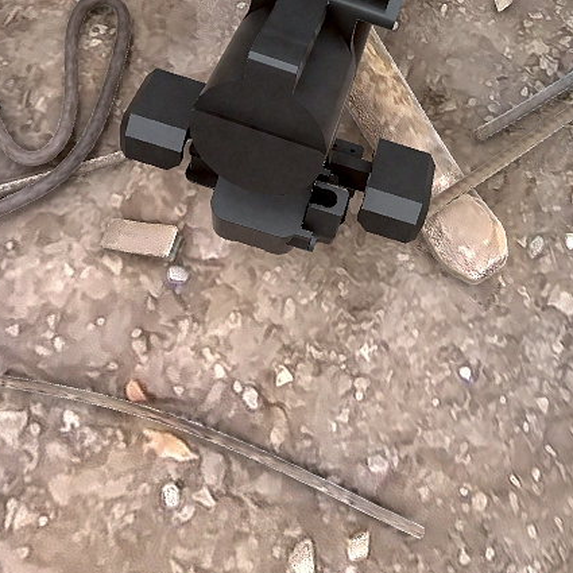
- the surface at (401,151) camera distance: 405 mm
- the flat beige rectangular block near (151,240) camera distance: 498 mm
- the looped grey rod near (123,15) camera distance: 511 mm
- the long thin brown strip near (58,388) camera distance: 479 mm
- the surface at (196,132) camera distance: 273 mm
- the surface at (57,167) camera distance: 492 mm
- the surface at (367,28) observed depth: 318 mm
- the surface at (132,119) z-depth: 383 mm
